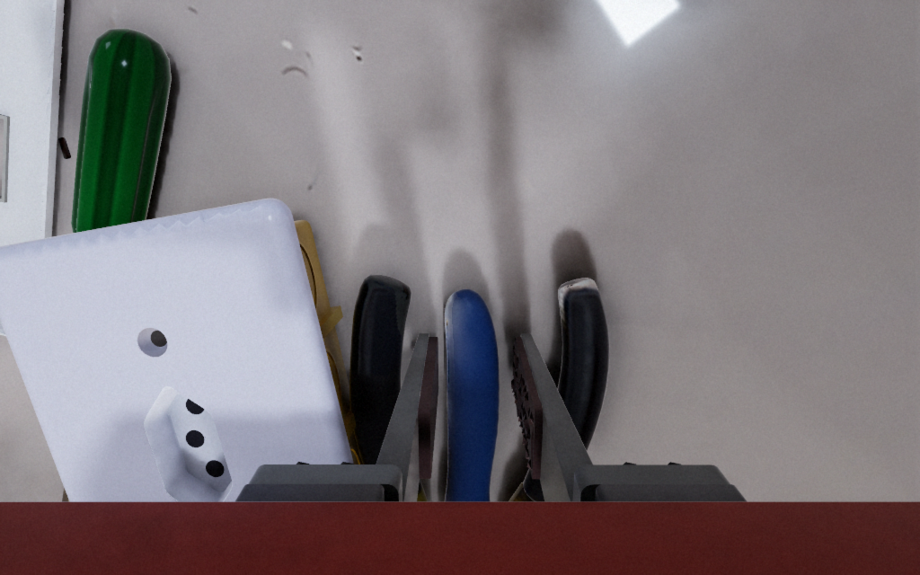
Q: You're trying to reach point [175, 171]. Move left or right?
A: left
Q: Compute the left/right, up/down and forward/back components of the move to point [301, 147], in the hand frame. Measure in cm.
A: 5.5 centimeters to the left, 7.0 centimeters up and 0.7 centimeters forward
Q: how far is point [366, 70] in front of gripper along the direction its pointing
Measure in cm.
A: 0.6 centimeters
Q: Shift needed to aim at point [366, 70], excluding any forward motion (cm)?
A: 3.4 centimeters to the left and 9.3 centimeters up
Q: If we only count the gripper's forward direction, how far is point [175, 171] from the fingertips (cm)?
A: 1.0 centimeters
